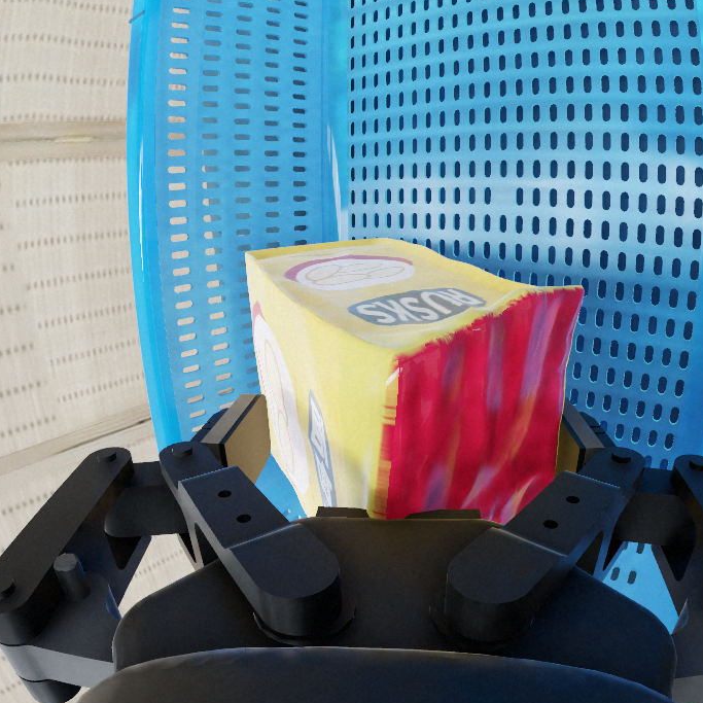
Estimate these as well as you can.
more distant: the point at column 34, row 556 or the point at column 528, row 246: point at column 528, row 246
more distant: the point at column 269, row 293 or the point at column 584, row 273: point at column 584, row 273
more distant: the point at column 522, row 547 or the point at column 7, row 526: point at column 7, row 526
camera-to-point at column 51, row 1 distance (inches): 21.5
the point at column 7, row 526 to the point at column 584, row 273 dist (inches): 35.0
